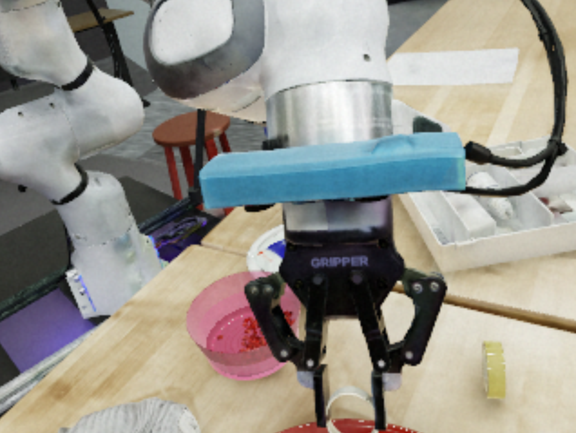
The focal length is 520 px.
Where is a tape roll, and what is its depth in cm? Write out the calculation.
Pixel: (497, 372)
Opposite edges: (493, 341), (493, 398)
Size in the image = 398 − 341 = 57 px
Physical size ≈ 4.5 cm
Distance = focal length × physical size ÷ size in the image = 520 × 4.5 ÷ 57 = 41.1 cm
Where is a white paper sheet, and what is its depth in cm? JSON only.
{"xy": [493, 62], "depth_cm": 112.0}
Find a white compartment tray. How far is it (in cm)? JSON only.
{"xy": [473, 247], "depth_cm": 55.9}
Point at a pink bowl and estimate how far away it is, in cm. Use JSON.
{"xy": [220, 316], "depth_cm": 56.5}
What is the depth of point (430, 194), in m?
0.671
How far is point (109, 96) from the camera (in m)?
0.793
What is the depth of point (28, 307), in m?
1.032
